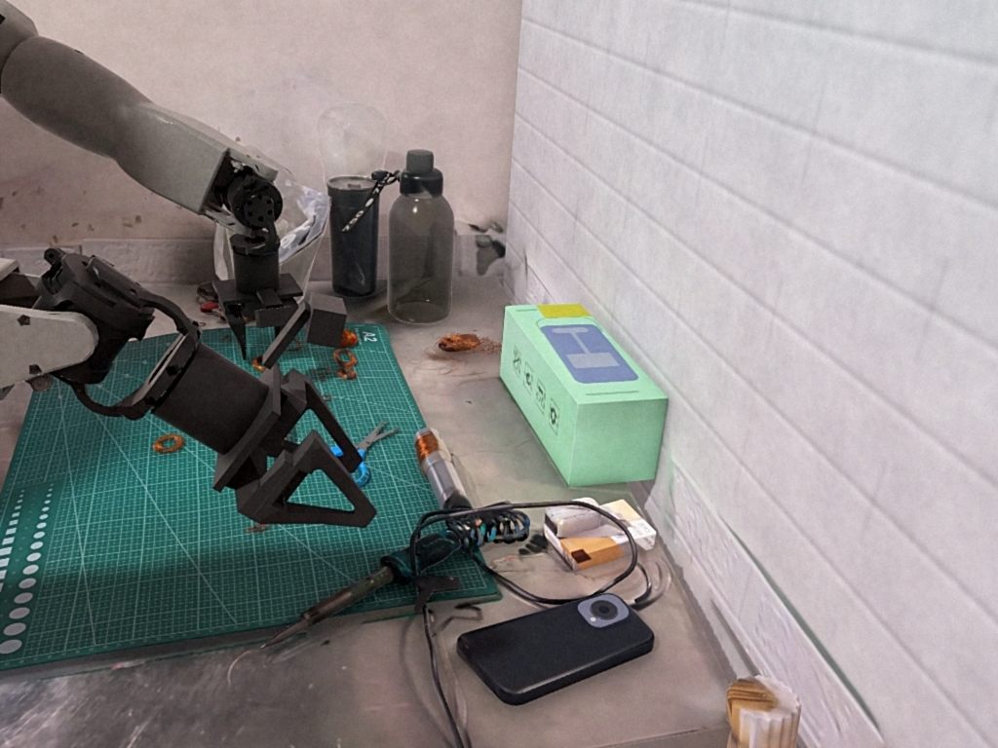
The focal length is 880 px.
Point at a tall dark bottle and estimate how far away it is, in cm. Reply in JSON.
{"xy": [419, 213], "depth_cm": 130.4}
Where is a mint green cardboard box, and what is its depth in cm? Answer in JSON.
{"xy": [570, 367], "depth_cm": 103.3}
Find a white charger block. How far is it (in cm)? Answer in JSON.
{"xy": [574, 517], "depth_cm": 88.5}
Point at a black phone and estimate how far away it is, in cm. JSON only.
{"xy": [570, 648], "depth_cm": 75.9}
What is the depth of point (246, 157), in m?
1.060
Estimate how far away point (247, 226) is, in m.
1.076
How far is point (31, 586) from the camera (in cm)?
80.3
